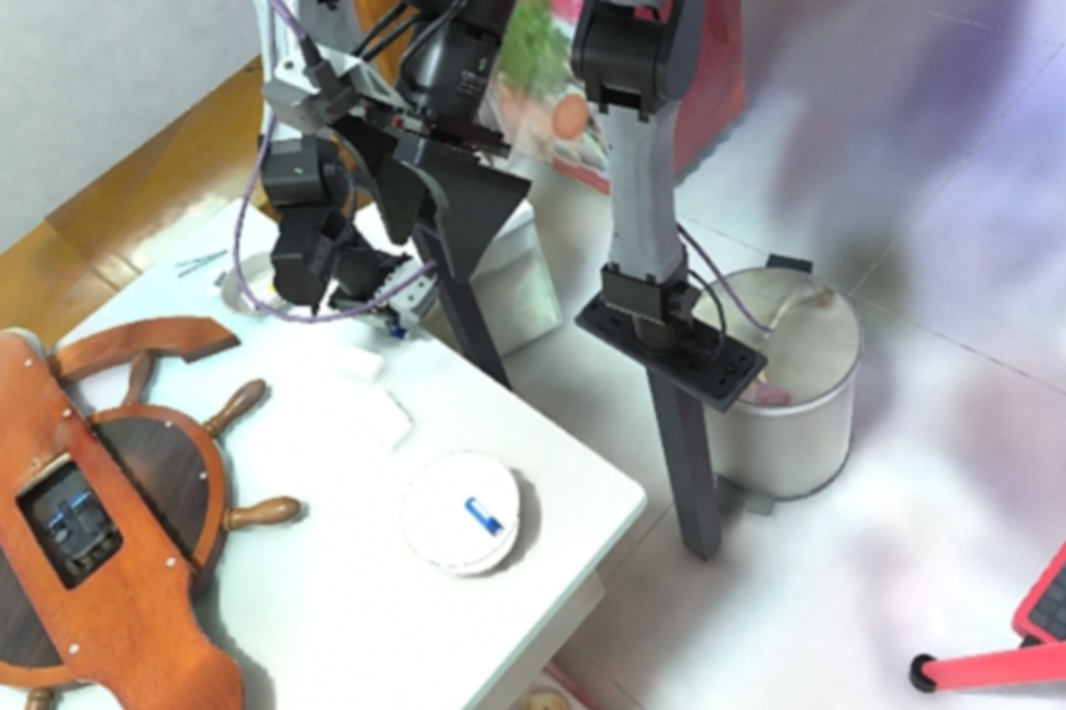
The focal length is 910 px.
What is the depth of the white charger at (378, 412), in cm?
110.2
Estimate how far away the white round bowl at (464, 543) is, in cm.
92.5
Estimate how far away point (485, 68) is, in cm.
57.1
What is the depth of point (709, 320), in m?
1.360
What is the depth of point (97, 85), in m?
2.113
